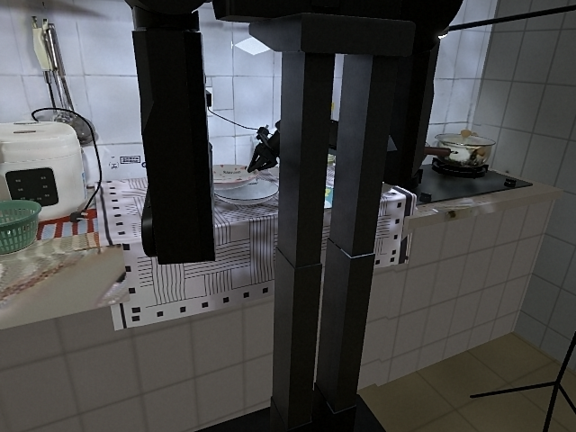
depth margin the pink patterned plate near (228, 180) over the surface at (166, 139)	574 millimetres
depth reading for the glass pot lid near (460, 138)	1664 millimetres
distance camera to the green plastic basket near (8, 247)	784 millimetres
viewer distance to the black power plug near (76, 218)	943 millimetres
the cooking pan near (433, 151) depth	1308 millimetres
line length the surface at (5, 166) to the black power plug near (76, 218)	182 millimetres
